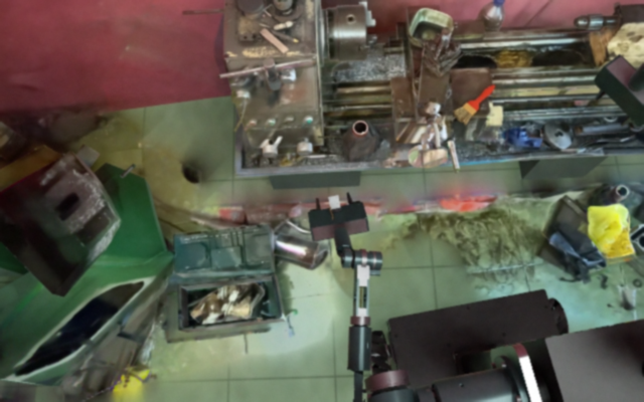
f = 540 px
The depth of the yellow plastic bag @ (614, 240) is 2.04 m.
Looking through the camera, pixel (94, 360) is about 2.04 m away.
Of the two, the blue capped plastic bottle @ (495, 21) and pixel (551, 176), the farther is pixel (551, 176).
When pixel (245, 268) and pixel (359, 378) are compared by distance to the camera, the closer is pixel (359, 378).
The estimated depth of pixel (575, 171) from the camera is 2.15 m.
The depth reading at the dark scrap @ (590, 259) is 2.04 m.
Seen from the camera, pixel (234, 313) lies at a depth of 2.02 m.
